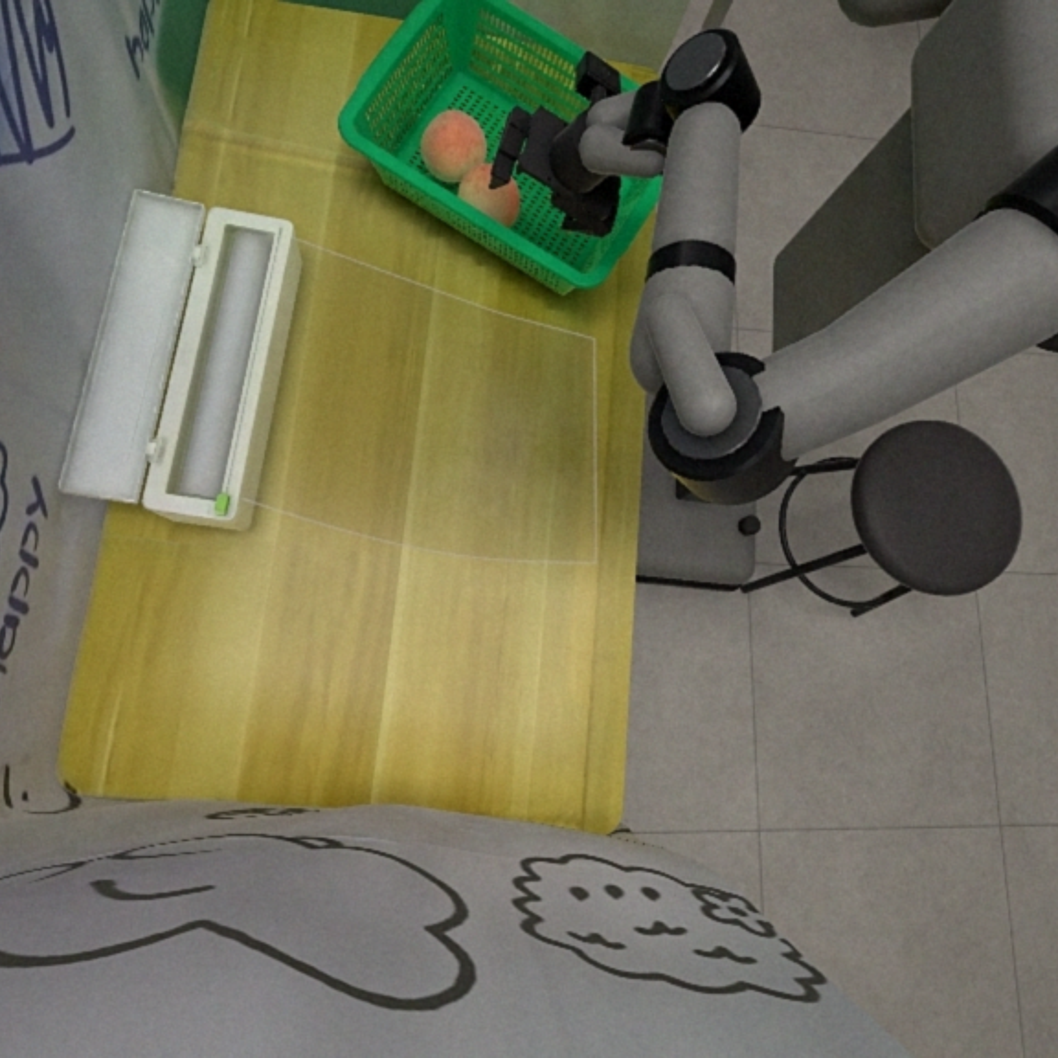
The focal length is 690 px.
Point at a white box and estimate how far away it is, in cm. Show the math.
Position in the image: (114, 452)
Edges: (152, 512), (215, 207)
Apparent size = √((215 - 152)² + (512 - 207)²) = 311 px
True size ≈ 34.6 cm
Depth = focal length · true size / apparent size = 690 · 34.6 / 311 = 76.8 cm
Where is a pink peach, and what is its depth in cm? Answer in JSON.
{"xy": [449, 142], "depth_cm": 82.2}
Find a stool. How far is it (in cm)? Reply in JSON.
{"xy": [959, 537], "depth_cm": 122.2}
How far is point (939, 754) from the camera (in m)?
1.64
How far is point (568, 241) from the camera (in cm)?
90.2
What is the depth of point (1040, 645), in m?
1.73
